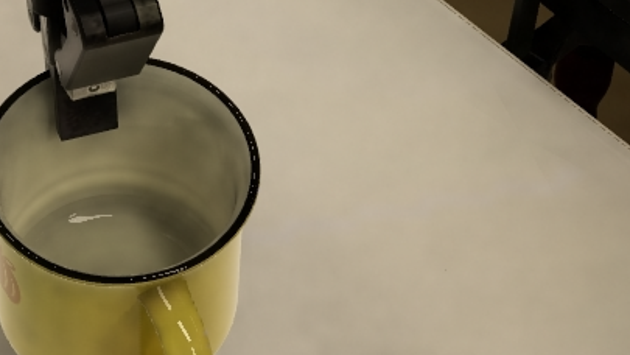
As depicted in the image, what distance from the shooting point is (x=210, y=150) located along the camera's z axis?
0.779 meters

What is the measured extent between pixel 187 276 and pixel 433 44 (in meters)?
0.262

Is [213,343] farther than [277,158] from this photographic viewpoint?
No

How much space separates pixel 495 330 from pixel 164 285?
19.0 centimetres

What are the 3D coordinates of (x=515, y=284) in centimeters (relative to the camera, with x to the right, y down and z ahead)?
(8.1, 4.3, 88.7)

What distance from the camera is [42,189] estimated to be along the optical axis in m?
0.804

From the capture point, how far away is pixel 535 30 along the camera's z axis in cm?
100.8

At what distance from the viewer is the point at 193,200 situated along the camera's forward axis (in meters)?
0.814

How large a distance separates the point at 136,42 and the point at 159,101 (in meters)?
0.092

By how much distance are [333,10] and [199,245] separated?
0.185 m

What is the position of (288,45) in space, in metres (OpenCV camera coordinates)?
(-0.011, -0.057, 0.953)

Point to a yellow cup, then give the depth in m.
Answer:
(153, 305), 0.725 m

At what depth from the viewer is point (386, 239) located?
89.5 centimetres

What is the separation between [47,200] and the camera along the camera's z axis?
81.2 cm

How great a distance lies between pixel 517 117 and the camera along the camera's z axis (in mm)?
939

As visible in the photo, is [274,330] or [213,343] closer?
[213,343]

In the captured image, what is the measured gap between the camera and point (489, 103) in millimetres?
942
